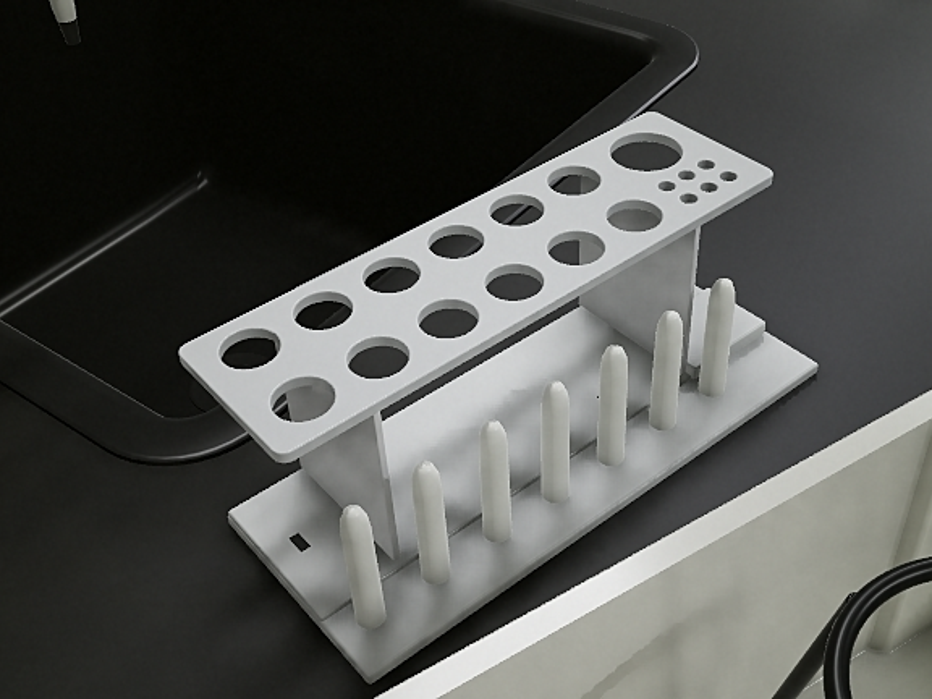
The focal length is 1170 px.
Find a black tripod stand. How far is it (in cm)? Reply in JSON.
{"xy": [837, 685], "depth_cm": 25.8}
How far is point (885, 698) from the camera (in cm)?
39.2
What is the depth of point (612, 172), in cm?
48.1
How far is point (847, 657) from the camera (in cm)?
26.4
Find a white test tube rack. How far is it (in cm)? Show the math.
Location: (372, 507)
Edges: (242, 538), (770, 170)
Apparent size = sqrt((770 - 242)^2 + (538 - 170)^2) = 644 px
Real size ≈ 25.6 cm
Distance = focal length * real size / apparent size = 1170 * 25.6 / 644 = 46.5 cm
